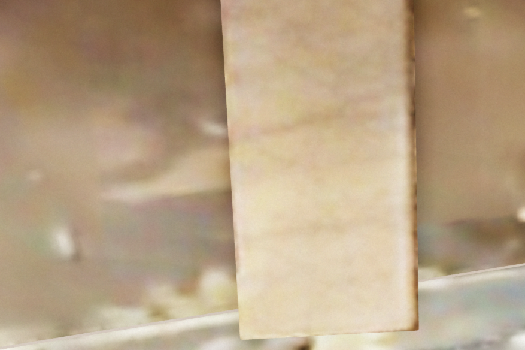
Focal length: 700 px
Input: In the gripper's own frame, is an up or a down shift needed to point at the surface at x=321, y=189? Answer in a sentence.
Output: To aim directly at the surface at x=321, y=189, the end effector must shift, in its own frame, down.
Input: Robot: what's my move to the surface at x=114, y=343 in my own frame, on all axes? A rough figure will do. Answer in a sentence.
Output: In the end effector's own frame, reaching the surface at x=114, y=343 takes a move of 6 cm to the left, 10 cm down and 11 cm forward.
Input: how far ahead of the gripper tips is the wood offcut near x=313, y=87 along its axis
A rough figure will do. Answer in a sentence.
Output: Along where the gripper points, the separation between its tips and the wood offcut near x=313, y=87 is 11 cm.
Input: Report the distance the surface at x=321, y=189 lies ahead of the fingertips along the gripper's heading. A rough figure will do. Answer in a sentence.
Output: The gripper's remaining advance to be level with the surface at x=321, y=189 is 10 cm.
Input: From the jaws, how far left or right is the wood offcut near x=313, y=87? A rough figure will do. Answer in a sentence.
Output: The horizontal offset in the image from the tool tip to the wood offcut near x=313, y=87 is 1 cm to the right.
